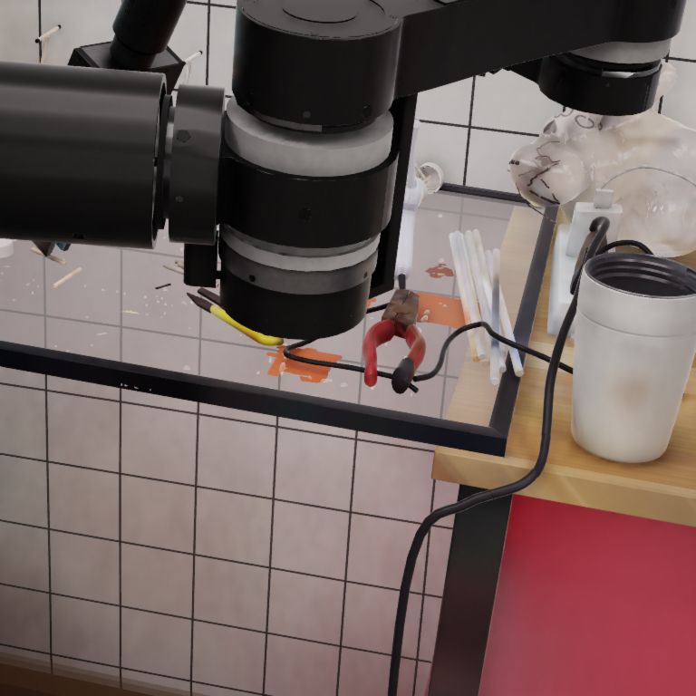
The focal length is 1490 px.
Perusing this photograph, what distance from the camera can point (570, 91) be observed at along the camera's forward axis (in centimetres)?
91.6

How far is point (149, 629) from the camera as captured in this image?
6.556 ft

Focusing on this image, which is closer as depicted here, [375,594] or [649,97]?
[649,97]

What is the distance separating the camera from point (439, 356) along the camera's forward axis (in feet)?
4.002

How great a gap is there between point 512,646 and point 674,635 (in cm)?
13.5

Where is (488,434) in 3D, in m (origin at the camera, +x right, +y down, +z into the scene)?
(0.104, 0.064, 1.107)

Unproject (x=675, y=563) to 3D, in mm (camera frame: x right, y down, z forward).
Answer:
(261, 171, 1183)

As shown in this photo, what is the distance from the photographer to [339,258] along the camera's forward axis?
30.79 inches

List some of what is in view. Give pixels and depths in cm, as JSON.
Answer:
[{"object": "tumbler", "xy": [624, 323], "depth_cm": 106.5}, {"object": "clear glue stick", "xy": [460, 285], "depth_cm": 138.3}, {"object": "thick black cable", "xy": [528, 481], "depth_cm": 107.5}, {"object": "thin black cable", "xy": [495, 335], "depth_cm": 123.5}, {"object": "red handled pliers", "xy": [404, 314], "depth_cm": 127.8}]

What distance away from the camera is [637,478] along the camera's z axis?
1099mm

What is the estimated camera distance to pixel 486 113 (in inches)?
63.87

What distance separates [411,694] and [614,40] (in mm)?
1248

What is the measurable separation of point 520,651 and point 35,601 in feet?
3.151

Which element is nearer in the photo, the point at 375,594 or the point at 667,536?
the point at 667,536

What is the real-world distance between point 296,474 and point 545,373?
0.661m

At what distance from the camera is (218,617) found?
1967 mm

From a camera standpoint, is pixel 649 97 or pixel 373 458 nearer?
pixel 649 97

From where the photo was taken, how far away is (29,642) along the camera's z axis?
80.72 inches
